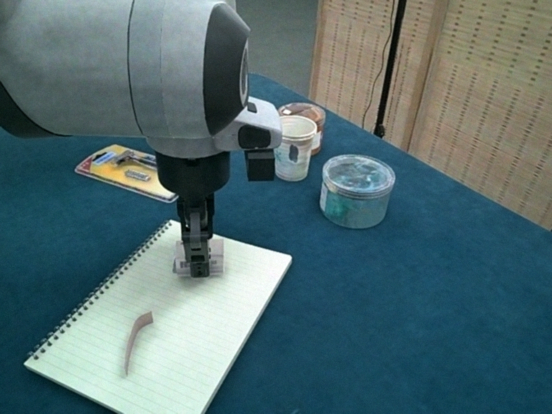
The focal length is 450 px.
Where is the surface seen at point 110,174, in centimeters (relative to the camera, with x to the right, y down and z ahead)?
(-26.6, -5.2, 71.6)

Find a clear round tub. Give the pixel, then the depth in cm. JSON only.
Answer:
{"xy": [371, 215], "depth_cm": 62.7}

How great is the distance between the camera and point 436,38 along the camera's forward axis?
1.201 m

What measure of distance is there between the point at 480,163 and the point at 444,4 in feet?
1.412

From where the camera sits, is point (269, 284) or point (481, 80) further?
point (481, 80)

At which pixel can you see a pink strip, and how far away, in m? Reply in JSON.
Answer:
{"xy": [140, 320], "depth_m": 0.466}

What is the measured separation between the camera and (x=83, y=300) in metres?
0.499

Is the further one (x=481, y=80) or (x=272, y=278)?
(x=481, y=80)

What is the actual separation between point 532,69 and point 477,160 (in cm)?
27.7

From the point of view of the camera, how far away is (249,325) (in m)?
0.482

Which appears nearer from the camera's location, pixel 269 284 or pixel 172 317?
pixel 172 317

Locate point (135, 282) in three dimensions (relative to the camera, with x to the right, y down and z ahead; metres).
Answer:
(-0.165, 0.089, 0.525)

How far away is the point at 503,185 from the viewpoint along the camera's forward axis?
3.947ft

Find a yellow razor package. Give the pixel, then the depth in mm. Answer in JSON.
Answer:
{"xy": [112, 170], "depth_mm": 725}

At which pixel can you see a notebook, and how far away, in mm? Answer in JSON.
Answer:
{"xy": [182, 318], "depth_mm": 486}

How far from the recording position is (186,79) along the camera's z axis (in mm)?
271

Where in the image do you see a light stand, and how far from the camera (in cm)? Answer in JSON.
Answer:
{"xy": [380, 133], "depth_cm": 124.6}

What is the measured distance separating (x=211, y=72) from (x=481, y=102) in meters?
1.087

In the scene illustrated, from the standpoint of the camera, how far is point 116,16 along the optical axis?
267 mm

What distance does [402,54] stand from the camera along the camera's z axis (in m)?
1.310

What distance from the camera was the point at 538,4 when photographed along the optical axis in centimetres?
99.1

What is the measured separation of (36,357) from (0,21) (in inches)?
12.93
